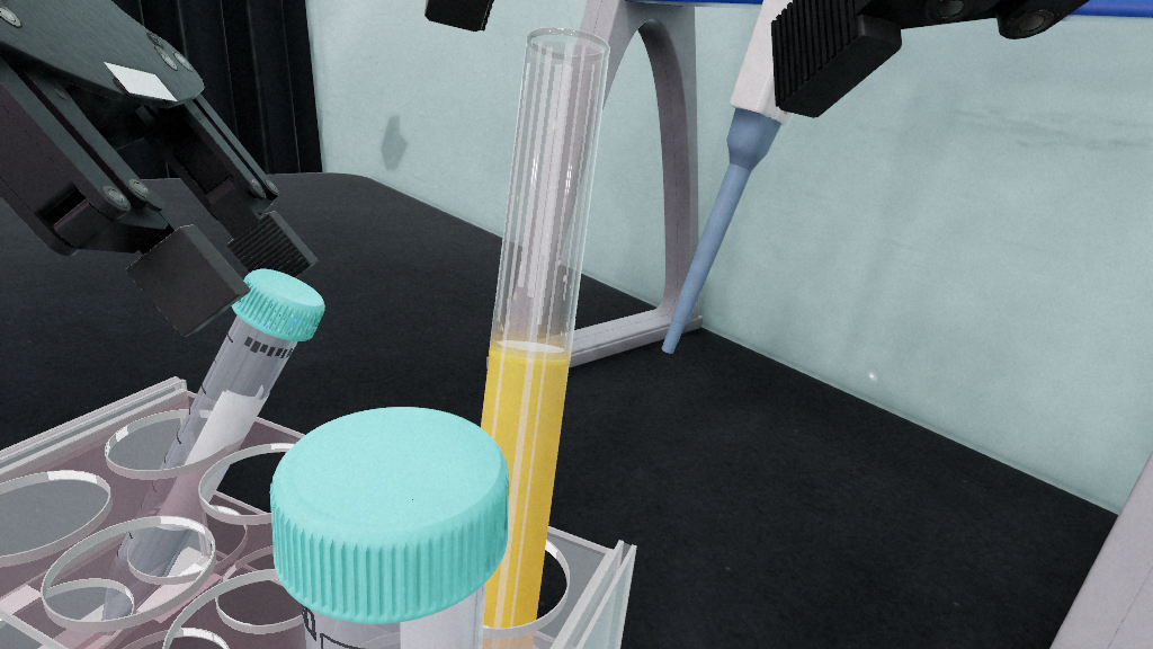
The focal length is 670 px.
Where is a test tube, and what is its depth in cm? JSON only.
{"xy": [514, 596], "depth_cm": 14.6}
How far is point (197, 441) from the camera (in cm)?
17.8
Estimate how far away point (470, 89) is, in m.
0.651
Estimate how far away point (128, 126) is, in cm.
18.6
